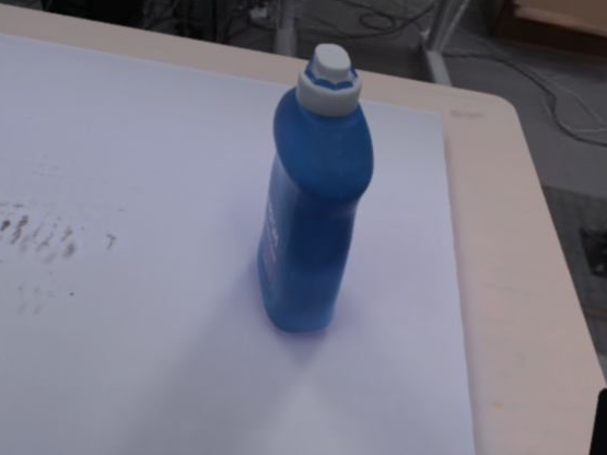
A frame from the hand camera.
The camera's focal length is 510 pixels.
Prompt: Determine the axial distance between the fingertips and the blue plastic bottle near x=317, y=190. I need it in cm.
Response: Something like 18.7 cm.

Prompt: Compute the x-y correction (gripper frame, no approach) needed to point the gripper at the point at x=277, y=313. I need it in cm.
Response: Move 2.2 cm left and 9.7 cm down.

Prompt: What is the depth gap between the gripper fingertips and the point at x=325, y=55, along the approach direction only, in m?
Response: Approximately 0.206 m.

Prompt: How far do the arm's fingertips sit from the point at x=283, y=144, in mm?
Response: 205 mm away.

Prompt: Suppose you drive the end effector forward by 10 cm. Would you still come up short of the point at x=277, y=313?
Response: yep

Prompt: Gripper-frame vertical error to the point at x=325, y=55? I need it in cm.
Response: Go 6.6 cm up.

